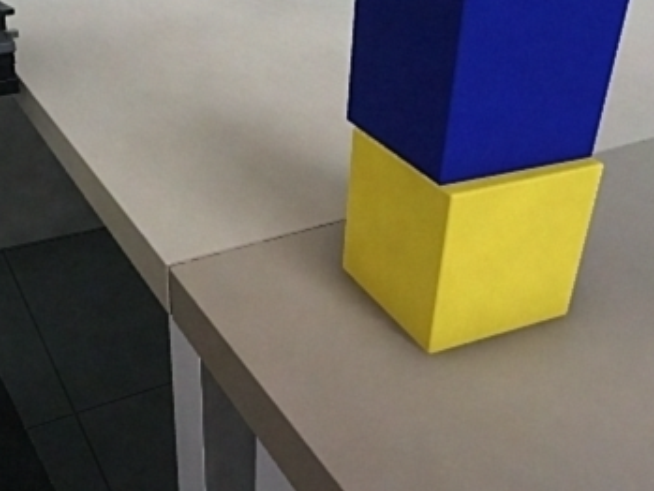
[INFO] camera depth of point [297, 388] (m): 0.243
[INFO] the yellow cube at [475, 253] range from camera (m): 0.249
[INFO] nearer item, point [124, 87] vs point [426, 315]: point [426, 315]
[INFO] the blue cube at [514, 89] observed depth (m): 0.231
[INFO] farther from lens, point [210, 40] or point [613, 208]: point [210, 40]
